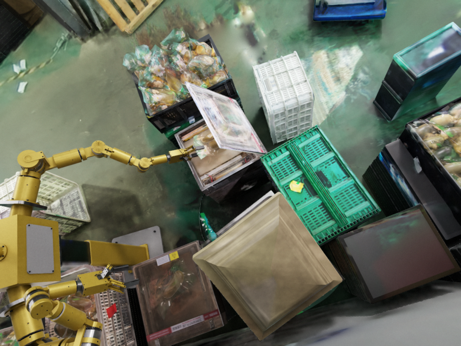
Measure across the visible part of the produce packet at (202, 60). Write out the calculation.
True span ≈ 10.9 cm
Edge pixels: (199, 70), (206, 54)
Apparent span = √((206 - 199)² + (70 - 54)²) = 17 px
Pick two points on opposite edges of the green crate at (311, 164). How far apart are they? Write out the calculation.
True span ≈ 59.8 cm
Edge pixels: (287, 141), (349, 227)
Apparent span = √((349 - 287)² + (227 - 141)²) = 106 px
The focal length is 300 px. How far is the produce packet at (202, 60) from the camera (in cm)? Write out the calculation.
Depth = focal length · true span / apparent span = 300 · 10.9 / 17 = 192.4 cm
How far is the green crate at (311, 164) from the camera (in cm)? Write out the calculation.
Depth = focal length · true span / apparent span = 300 · 59.8 / 106 = 169.2 cm
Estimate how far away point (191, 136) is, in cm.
202.4
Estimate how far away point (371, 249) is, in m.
1.468
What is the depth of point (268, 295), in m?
1.245
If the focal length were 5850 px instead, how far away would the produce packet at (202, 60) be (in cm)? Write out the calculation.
Depth = focal length · true span / apparent span = 5850 · 10.9 / 17 = 3750.9 cm
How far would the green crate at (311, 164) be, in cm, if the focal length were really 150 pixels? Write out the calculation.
Depth = focal length · true span / apparent span = 150 · 59.8 / 106 = 84.6 cm
